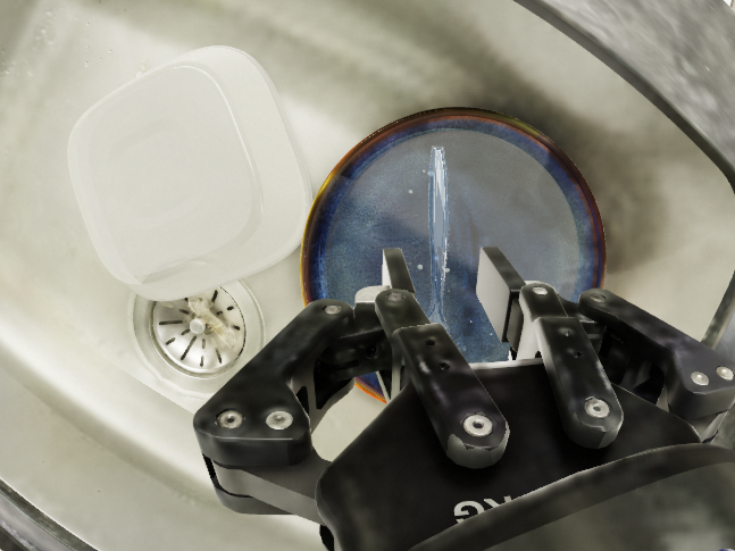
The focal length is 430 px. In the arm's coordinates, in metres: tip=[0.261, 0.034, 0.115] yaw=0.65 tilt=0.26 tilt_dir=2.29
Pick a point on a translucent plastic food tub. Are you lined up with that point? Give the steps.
Translucent plastic food tub: at (192, 168)
Where the gripper would land: (406, 238)
Offset right in the picture ≈ -0.134 m
Offset up in the picture ≈ 0.052 m
Picture right, in the arm's axes = (cos(yaw), sin(yaw)) = (cos(0.65), sin(0.65)) = (0.796, 0.605)
Picture up, in the arm's axes = (-sin(yaw), cos(yaw)) = (-0.605, 0.796)
Move = offset right * picture right + offset up * picture up = -0.134 * (0.796, 0.605) + 0.052 * (-0.605, 0.796) = (-0.138, -0.040) m
Target = tip + move = (0.261, 0.034) + (-0.138, -0.040) = (0.123, -0.006) m
Distance to move = sqrt((-0.138)^2 + (-0.040)^2) = 0.144 m
Lined up (within 0.02 m)? 0.144 >= 0.02, so no
